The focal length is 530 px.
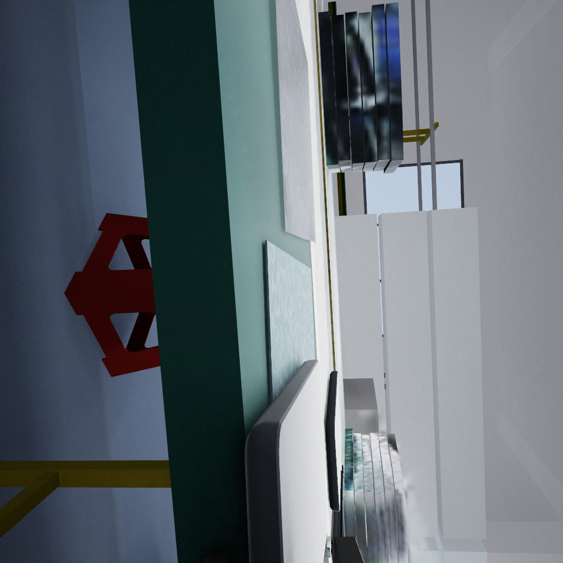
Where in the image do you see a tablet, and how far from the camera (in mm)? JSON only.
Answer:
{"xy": [332, 406], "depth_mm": 682}

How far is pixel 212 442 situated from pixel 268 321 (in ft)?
0.216

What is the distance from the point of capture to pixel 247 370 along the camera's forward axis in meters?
0.196

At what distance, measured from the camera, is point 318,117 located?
0.888 meters

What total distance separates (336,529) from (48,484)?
25.02 inches

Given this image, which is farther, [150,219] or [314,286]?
[314,286]

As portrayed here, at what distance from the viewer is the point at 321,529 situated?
0.309 meters

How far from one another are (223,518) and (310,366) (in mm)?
132

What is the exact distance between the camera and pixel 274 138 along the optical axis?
0.299 meters

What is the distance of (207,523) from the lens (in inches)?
7.55

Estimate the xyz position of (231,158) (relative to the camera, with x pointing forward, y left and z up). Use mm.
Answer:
(186, 18, 43)

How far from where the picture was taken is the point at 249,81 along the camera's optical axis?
229 mm

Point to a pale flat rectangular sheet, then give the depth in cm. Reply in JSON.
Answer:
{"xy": [288, 272], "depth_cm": 31.6}

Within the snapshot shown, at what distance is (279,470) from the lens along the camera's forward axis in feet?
0.542

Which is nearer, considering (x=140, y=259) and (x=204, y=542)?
(x=204, y=542)

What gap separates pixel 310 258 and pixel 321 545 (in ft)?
0.900

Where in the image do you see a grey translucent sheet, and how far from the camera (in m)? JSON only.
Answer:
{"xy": [303, 199], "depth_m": 0.439}

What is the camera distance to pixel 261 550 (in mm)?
165

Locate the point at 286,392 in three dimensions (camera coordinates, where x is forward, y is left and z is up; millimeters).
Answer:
(229, -2, -48)

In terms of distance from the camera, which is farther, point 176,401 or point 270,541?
point 176,401
